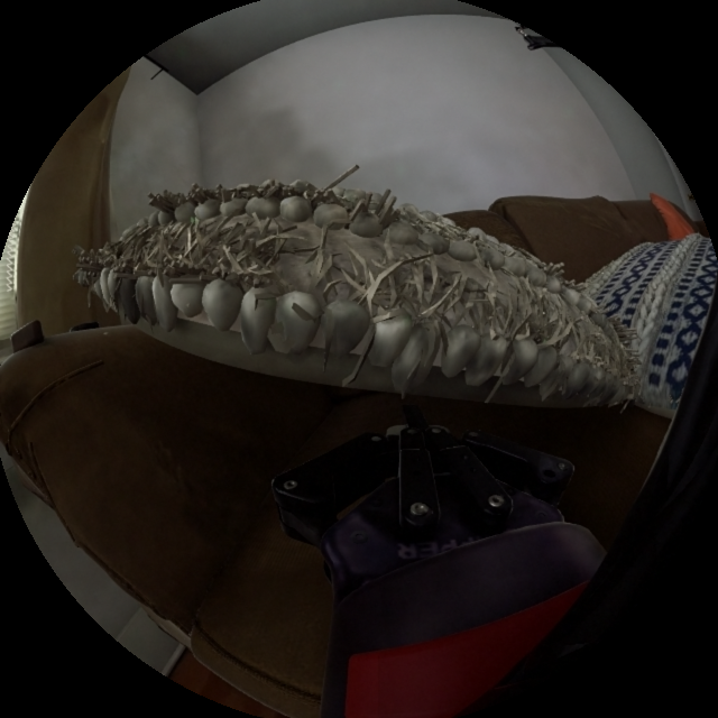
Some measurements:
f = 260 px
est. distance the spot at x=471, y=268 to the throw pillow seen at x=287, y=268: 0.085 meters.
3D dist the spot at x=193, y=331 to the spot at x=573, y=488: 0.265 meters.
estimated depth of the spot at x=396, y=84: 0.691 meters.
distance from the spot at x=284, y=135 to the spot at x=265, y=379: 1.182 meters.
the throw pillow seen at x=287, y=268 z distance from camera: 0.090 meters.
depth reading for the spot at x=352, y=176: 0.851 meters.
measured distance the spot at x=352, y=176 to the spot at x=396, y=84: 0.605 meters.
nearer of the spot at x=265, y=379 and the spot at x=193, y=331: The spot at x=193, y=331.
